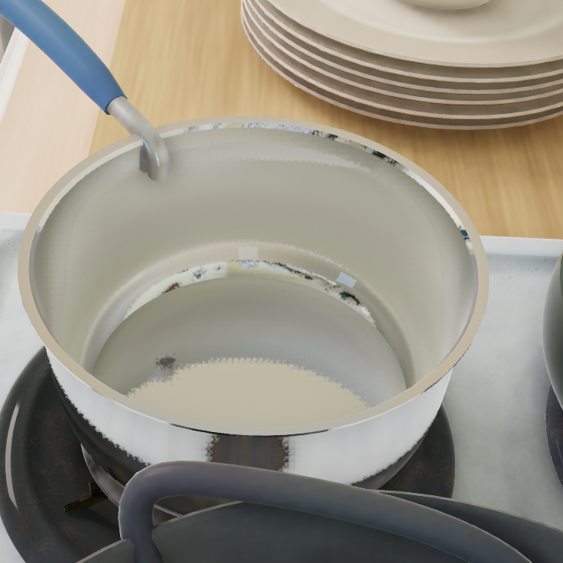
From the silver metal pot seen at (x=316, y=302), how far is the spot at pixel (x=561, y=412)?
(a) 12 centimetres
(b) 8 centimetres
a
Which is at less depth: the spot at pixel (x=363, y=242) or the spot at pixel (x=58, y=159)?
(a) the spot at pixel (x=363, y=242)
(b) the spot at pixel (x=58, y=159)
a
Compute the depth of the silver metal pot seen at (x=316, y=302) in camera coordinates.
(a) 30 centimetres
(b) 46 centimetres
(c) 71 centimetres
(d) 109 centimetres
b
